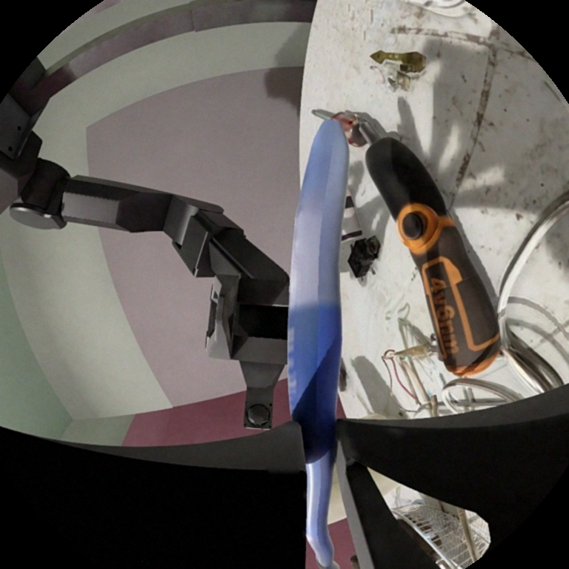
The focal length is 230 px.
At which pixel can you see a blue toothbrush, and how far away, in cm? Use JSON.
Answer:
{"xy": [314, 366], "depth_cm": 5.5}

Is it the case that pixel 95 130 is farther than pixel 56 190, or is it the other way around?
pixel 95 130

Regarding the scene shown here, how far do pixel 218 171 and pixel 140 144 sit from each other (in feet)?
1.741

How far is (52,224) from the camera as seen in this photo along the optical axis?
274 mm

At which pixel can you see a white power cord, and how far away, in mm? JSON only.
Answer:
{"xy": [541, 233], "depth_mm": 62}

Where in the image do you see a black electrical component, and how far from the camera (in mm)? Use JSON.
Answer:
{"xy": [358, 263], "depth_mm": 269}

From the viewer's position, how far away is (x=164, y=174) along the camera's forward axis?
1.062 metres

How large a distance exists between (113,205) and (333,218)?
433mm

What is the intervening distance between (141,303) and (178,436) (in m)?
0.814

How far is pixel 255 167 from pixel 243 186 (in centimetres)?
13.2

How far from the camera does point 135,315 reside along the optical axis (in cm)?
117.8

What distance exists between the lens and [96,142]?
90.6 centimetres

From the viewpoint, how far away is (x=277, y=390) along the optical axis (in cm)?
134.0

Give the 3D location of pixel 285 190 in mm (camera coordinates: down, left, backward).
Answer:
(-519, -6, -1215)

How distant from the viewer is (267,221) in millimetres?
1230

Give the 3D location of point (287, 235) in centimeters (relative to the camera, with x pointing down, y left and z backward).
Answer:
(-27.3, -1.4, -126.7)

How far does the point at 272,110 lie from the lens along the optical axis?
109.8cm

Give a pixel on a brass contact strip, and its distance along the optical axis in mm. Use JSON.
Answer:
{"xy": [405, 58], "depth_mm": 91}

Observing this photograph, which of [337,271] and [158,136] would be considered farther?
[158,136]

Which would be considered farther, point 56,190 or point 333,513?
point 56,190

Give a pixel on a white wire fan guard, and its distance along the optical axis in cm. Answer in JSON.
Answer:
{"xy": [393, 511], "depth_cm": 19.3}

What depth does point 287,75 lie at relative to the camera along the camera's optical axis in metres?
1.053
